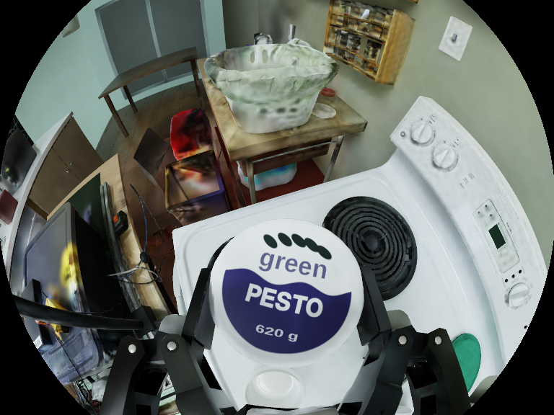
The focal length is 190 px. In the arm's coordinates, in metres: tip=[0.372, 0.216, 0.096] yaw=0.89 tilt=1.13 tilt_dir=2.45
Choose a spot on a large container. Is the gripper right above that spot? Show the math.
Large container: pixel (254, 102)
Going straight down, the gripper lands at: (277, 292)
Gap right in the picture ~ -0.057 m
Gap up in the picture ~ 0.414 m
Picture right, in the arm's axes = (cos(yaw), sin(yaw)) = (cos(0.89), sin(0.89)) = (0.629, 0.777)
Picture up, in the arm's axes = (-sin(yaw), cos(yaw)) = (-0.777, 0.629)
Move = gap right * picture right + gap up * picture up = -0.057 * (0.629, 0.777) + 0.414 * (-0.777, 0.629) = (-0.358, 0.216) m
Target = tip + move = (0.372, 0.216) + (-0.358, 0.216) = (0.014, 0.432) m
Length of the move = sqrt((-0.358)**2 + 0.216**2) = 0.418 m
Lined up (within 0.02 m)? 0.418 >= 0.02, so no
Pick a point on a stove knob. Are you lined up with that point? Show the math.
Stove knob: pixel (445, 150)
Going straight down, the gripper lands at: (277, 292)
Gap right in the picture ~ 0.319 m
Gap up in the picture ~ 0.202 m
Picture right, in the arm's axes = (cos(yaw), sin(yaw)) = (cos(0.89), sin(0.89)) = (0.629, 0.777)
Picture up, in the arm's axes = (-sin(yaw), cos(yaw)) = (-0.777, 0.629)
Move = gap right * picture right + gap up * picture up = 0.319 * (0.629, 0.777) + 0.202 * (-0.777, 0.629) = (0.044, 0.375) m
Target = tip + move = (0.372, 0.216) + (0.044, 0.375) = (0.416, 0.591) m
Length of the move = sqrt(0.044**2 + 0.375**2) = 0.378 m
Lined up (within 0.02 m)? 0.378 >= 0.02, so no
